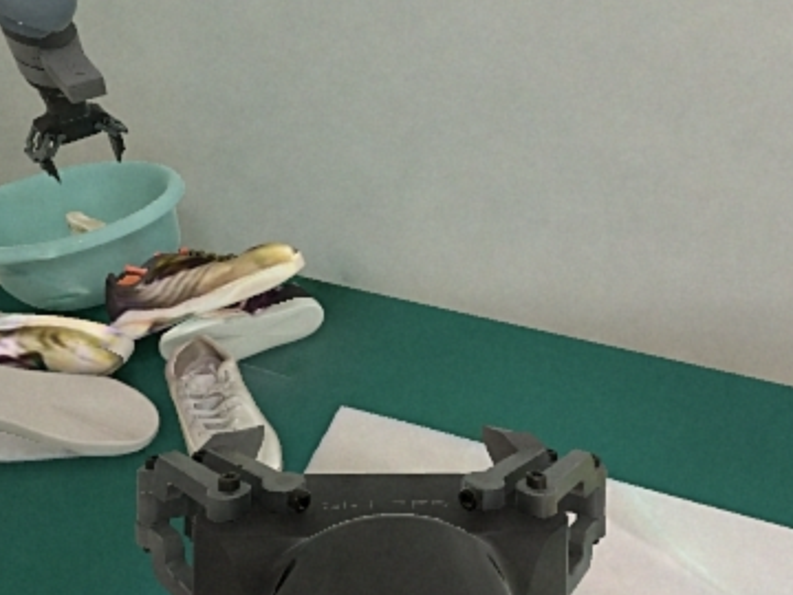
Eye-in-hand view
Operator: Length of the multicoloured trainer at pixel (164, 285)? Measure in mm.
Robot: 270 mm.
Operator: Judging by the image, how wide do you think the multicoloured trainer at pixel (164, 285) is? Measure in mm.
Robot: 90 mm.
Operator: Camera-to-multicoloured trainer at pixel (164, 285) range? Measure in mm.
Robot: 608 mm.
